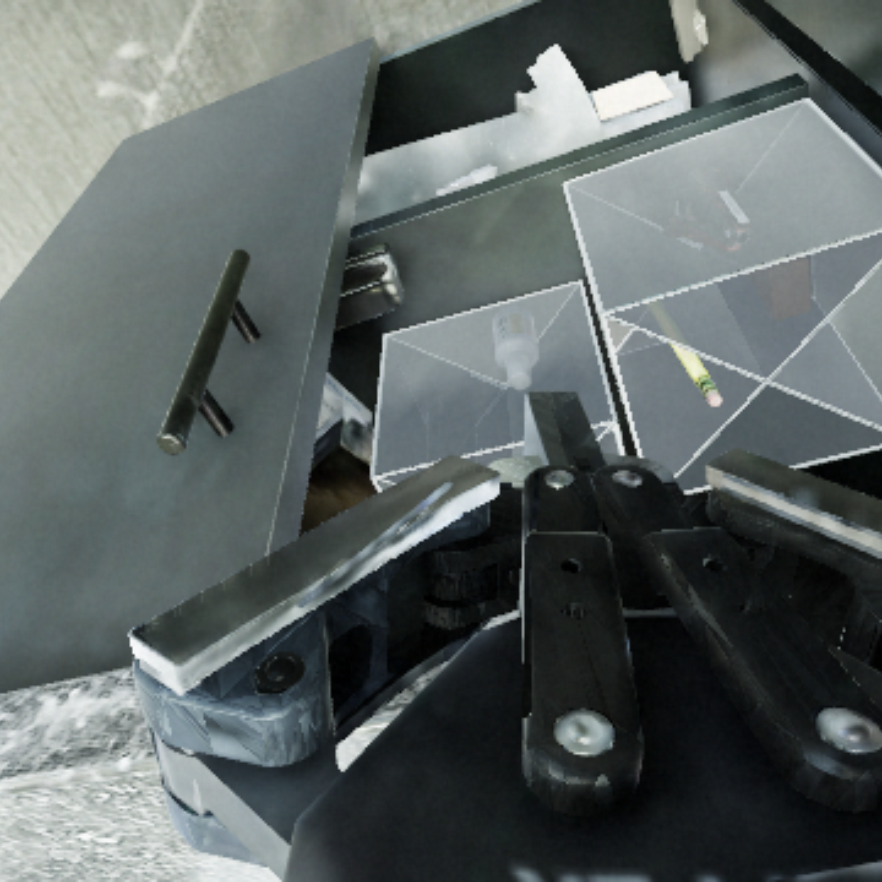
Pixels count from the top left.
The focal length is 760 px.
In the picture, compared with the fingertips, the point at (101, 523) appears lower.
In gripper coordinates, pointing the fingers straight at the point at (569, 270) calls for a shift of 0.077m right and 0.060m down.
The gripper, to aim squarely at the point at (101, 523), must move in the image down.
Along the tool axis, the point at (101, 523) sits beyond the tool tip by 0.138m.
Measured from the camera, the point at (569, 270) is 0.536m away.
